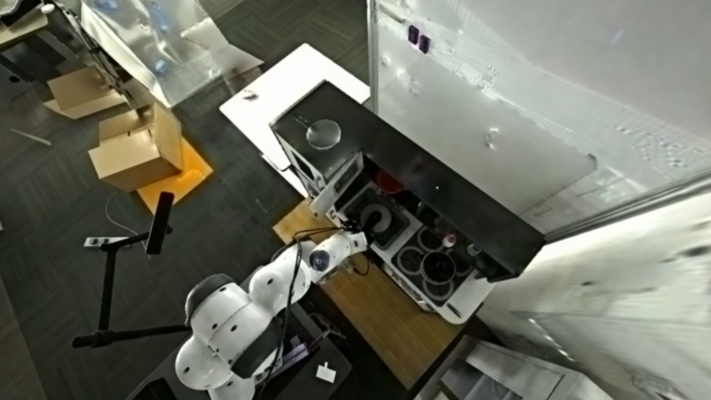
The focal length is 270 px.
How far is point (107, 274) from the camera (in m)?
0.795
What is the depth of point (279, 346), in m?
0.527
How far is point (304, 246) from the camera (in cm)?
89.3
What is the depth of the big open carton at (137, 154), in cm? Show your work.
True size ≈ 68.4 cm
Edges: (123, 113), (149, 185)
Size in the image = √((149 − 123)² + (185 − 113)²) = 77 px
Depth = focal length × true size / size in the image = 270 × 68.4 / 77 = 239.8 cm
